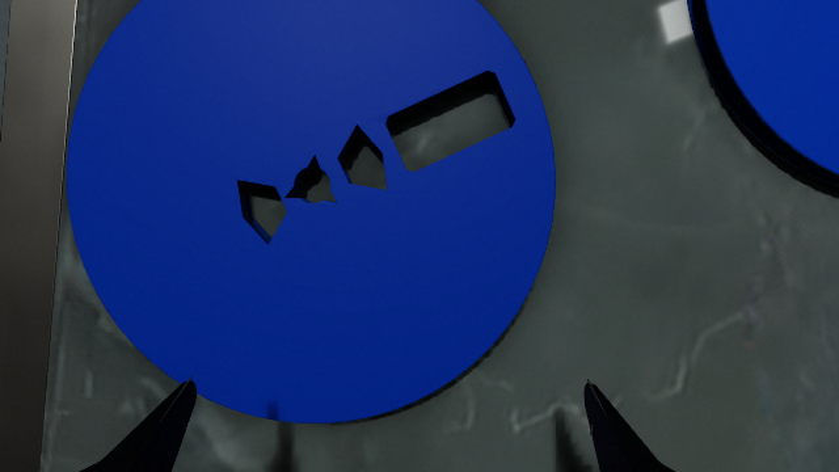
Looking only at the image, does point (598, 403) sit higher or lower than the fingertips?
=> In the image, point (598, 403) appears lower than the fingertips.
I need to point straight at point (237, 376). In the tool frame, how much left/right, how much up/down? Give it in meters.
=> It's 0.059 m left and 0.038 m down in the gripper's frame.
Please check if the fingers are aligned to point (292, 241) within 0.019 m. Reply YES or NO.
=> NO
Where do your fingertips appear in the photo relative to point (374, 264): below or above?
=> The fingertips appear below point (374, 264) in the photo.
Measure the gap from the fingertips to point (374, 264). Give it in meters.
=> The fingertips are 0.047 m from point (374, 264).
